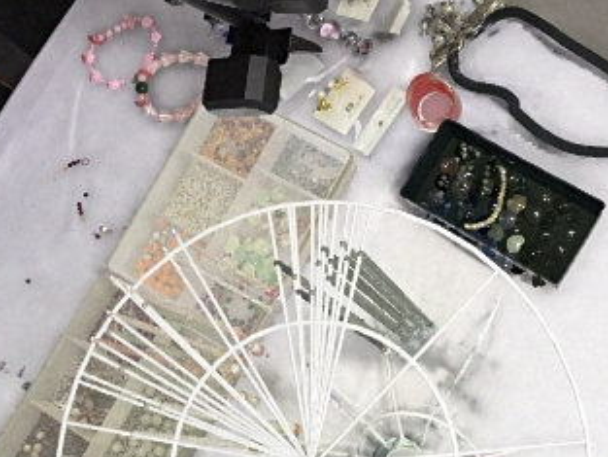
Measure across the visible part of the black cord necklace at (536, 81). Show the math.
Actual span ≈ 7.9 cm
Edge pixels: (514, 118), (566, 35)
Span in the image = √((566 − 514)² + (118 − 35)²) = 98 px
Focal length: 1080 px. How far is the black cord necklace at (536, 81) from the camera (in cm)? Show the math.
Distance = focal length × actual span / span in the image = 1080 × 7.9 / 98 = 87.1 cm
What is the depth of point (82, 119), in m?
0.940
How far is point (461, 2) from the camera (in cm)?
89.4
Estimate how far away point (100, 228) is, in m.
0.905
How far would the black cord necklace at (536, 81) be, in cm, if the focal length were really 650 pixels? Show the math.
Distance = focal length × actual span / span in the image = 650 × 7.9 / 98 = 52.4 cm
